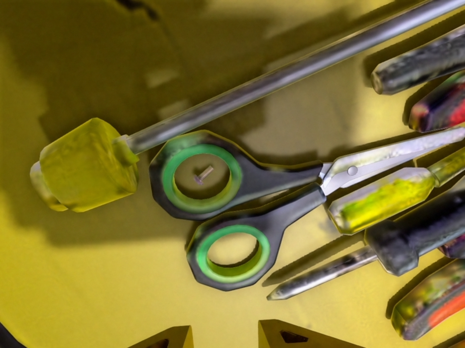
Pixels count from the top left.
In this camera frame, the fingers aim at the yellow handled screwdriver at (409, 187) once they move up.
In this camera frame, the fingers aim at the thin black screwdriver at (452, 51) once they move up.
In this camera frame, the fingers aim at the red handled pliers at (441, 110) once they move up.
